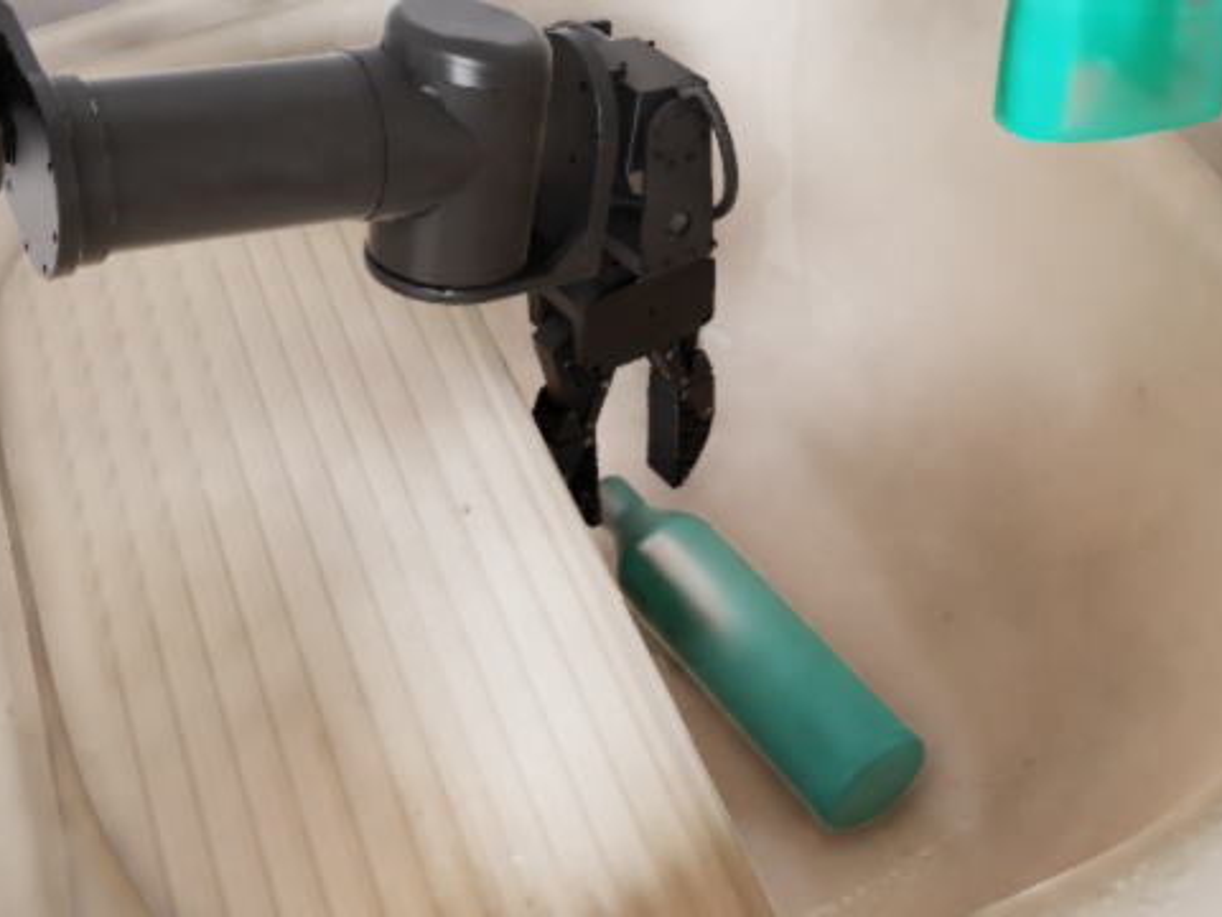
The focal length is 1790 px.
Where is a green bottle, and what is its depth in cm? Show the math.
Location: (759, 691)
Edge pixels: (700, 686), (789, 601)
Span in the image = √((789 - 700)² + (686 - 601)²) = 123 px
Real span ≈ 6.3 cm
Distance = focal length · real span / span in the image = 1790 · 6.3 / 123 = 91.7 cm
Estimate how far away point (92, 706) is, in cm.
71.9
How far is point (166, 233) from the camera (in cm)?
72.7
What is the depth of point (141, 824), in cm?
68.3
